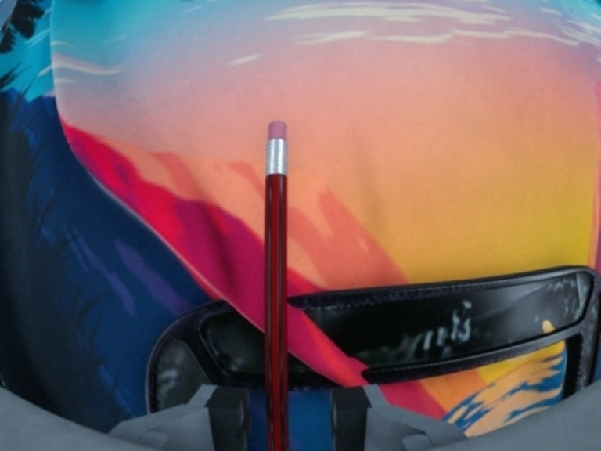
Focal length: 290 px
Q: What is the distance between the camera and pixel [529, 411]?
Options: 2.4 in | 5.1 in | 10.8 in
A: 5.1 in
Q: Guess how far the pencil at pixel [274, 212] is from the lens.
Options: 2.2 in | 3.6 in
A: 3.6 in
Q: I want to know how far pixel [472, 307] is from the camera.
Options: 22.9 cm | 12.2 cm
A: 12.2 cm
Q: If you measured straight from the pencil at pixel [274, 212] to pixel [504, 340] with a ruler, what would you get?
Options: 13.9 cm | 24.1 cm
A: 13.9 cm
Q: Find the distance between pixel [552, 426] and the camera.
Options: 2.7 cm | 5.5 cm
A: 2.7 cm
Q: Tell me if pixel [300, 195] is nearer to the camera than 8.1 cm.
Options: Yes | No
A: No
